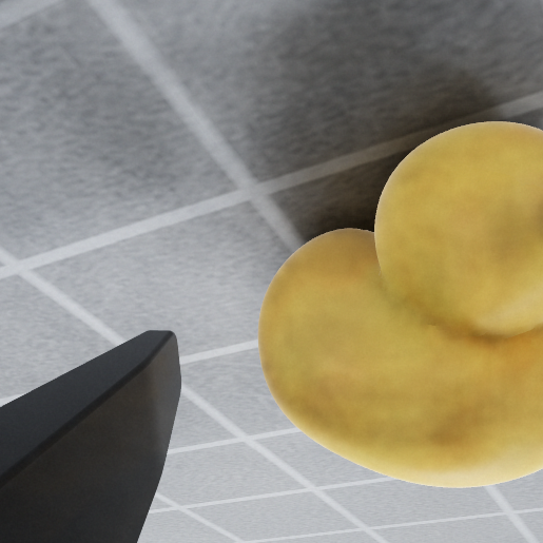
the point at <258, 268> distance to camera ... 4.9 inches
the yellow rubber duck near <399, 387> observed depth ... 3.3 inches
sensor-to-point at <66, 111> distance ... 4.0 inches
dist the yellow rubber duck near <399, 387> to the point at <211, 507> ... 6.3 inches
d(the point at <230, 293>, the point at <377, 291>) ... 1.7 inches
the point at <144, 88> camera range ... 3.8 inches
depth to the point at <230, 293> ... 5.2 inches
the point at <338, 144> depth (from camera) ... 4.0 inches
